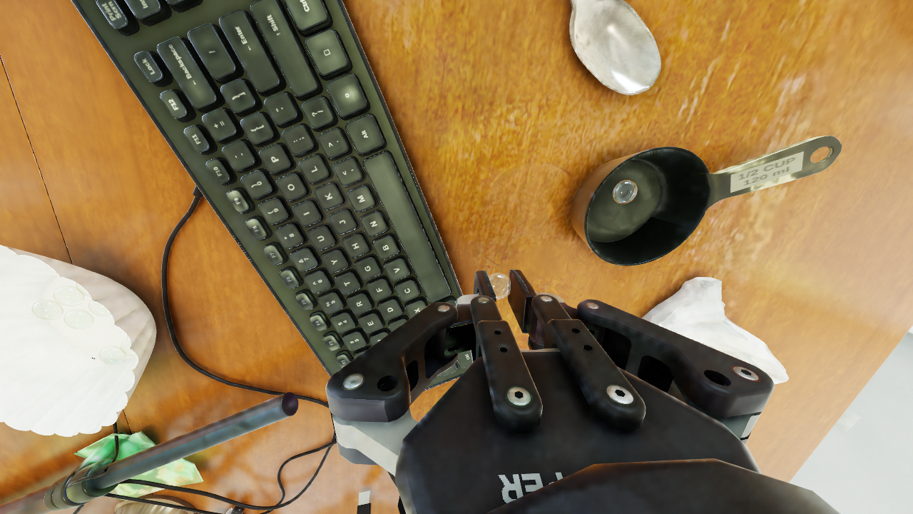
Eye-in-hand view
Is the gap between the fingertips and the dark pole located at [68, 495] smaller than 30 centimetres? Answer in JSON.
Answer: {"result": false}
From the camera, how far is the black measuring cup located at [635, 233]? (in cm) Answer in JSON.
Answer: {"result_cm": 22.2}
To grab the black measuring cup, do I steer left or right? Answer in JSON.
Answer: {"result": "right"}
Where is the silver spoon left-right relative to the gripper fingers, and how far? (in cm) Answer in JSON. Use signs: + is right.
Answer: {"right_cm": 8.4}
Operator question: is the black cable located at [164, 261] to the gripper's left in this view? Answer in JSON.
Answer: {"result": true}
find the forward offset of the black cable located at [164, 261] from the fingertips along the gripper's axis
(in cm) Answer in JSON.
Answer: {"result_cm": 5.6}
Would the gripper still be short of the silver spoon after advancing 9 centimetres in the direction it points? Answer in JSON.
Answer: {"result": false}
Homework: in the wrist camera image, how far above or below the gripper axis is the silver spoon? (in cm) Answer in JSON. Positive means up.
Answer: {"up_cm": 14.2}
